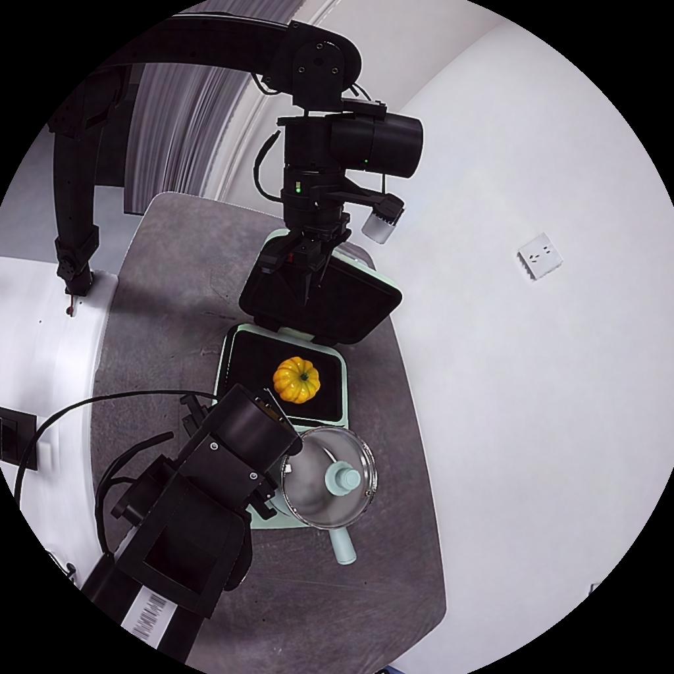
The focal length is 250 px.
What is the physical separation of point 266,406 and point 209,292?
1.301 ft

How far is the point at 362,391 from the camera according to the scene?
60.4 centimetres

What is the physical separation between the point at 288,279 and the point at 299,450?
0.180m

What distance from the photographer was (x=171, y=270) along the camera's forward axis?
0.444 meters

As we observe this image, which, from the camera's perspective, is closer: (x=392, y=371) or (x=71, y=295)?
(x=71, y=295)

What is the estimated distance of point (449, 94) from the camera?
1.876ft

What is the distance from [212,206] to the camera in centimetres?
58.2

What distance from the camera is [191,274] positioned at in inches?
18.57

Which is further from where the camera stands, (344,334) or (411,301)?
(411,301)

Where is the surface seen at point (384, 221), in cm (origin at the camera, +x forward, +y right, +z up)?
(18.3, 3.8, 9.3)

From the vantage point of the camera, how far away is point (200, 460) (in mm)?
122

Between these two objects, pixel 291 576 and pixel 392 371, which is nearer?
pixel 291 576

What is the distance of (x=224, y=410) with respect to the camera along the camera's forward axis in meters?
0.149

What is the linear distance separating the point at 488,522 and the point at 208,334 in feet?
2.612

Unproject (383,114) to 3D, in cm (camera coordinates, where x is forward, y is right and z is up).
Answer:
(13.8, 3.6, 17.5)

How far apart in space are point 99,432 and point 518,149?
112.7cm

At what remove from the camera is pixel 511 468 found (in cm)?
42.3

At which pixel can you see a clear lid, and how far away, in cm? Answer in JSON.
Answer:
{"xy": [336, 491], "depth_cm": 28.6}

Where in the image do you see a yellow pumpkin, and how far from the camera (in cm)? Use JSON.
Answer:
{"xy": [292, 376], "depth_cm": 39.8}
